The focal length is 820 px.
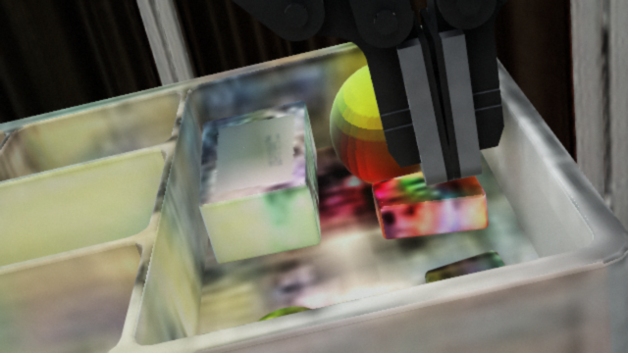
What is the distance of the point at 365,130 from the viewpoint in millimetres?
215

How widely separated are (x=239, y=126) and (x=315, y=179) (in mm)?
29

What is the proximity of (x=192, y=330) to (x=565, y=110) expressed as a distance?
2.421 feet

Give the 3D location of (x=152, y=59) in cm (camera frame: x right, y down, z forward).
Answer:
(-19.3, -14.0, 97.8)

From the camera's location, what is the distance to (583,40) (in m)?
0.805

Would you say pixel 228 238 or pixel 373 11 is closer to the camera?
pixel 373 11

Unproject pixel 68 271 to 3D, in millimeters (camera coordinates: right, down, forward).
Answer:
(-54, 21, 178)

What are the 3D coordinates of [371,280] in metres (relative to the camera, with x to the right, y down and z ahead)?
(0.014, 0.025, 0.198)

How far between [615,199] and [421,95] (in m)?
0.771

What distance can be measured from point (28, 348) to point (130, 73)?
828 millimetres

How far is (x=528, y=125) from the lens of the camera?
18.2 cm

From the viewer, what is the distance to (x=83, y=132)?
0.250 m

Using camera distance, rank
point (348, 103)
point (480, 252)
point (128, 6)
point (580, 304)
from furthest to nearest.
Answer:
point (128, 6), point (348, 103), point (480, 252), point (580, 304)

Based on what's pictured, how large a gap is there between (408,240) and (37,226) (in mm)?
100

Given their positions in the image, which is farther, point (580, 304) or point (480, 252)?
point (480, 252)

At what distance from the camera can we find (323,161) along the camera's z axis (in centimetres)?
25.5

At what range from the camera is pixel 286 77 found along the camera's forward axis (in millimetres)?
247

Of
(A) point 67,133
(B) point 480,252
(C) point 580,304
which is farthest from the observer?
(A) point 67,133

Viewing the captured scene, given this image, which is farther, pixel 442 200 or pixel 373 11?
pixel 442 200

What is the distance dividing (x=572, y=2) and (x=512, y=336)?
0.707 meters

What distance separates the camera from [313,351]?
14.1 centimetres

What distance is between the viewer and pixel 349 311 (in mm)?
140

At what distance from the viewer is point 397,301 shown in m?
0.140
